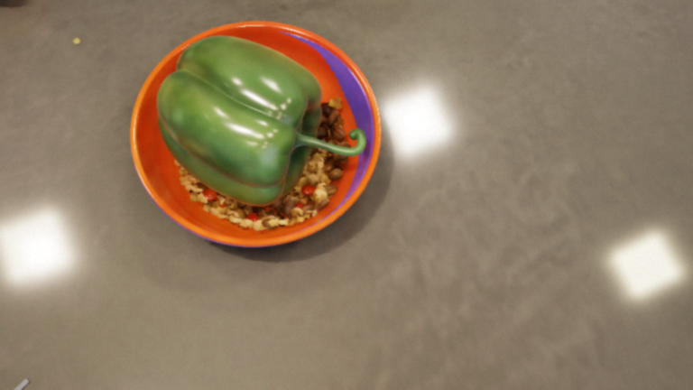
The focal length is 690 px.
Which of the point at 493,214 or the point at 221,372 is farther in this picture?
the point at 493,214

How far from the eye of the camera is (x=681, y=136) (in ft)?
1.497

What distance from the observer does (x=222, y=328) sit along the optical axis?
39.0 centimetres

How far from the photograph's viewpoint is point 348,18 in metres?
0.472

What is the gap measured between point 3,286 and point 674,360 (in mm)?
388

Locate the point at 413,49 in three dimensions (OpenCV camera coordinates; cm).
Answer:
(4.5, -9.9, 46.7)

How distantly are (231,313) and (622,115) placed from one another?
0.934ft

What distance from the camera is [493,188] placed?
433 millimetres

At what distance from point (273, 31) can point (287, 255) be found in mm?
134

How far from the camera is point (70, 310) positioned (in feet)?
1.273

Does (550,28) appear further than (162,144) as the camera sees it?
Yes

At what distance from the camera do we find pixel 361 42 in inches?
18.33

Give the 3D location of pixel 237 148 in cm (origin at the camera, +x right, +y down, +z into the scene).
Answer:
(-5.4, -2.3, 34.0)

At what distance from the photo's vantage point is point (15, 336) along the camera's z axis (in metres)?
0.381

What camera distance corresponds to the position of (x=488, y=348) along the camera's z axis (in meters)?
0.396

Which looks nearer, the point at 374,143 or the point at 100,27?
the point at 374,143

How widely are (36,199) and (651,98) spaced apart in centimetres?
39.9
